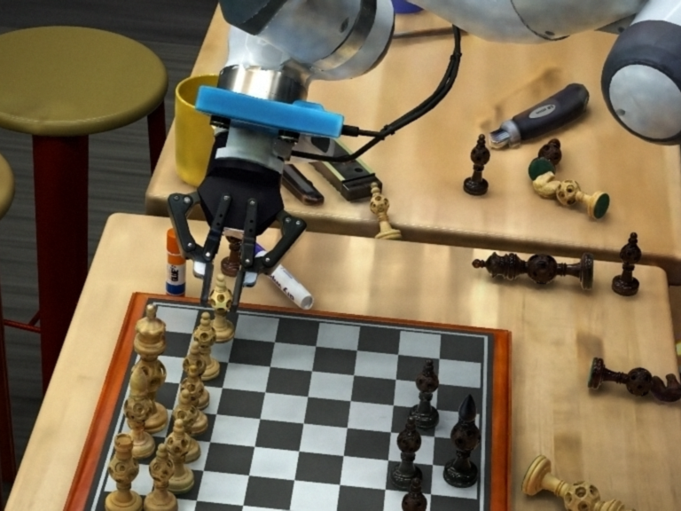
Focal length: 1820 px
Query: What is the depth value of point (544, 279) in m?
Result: 1.9 m
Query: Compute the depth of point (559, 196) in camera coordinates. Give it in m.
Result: 2.0 m
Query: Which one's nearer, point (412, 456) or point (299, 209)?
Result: point (412, 456)
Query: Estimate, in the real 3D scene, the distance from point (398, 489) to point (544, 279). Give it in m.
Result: 0.4 m
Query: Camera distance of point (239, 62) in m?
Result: 1.7 m
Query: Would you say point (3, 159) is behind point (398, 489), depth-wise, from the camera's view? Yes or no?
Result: yes
